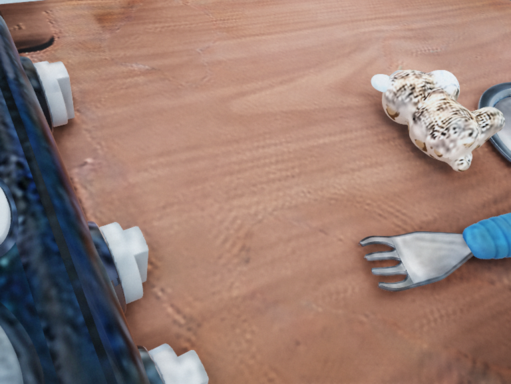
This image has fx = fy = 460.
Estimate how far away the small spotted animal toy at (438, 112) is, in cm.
23.6
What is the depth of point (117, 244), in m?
0.151
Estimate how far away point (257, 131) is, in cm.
24.1
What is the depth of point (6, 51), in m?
0.184
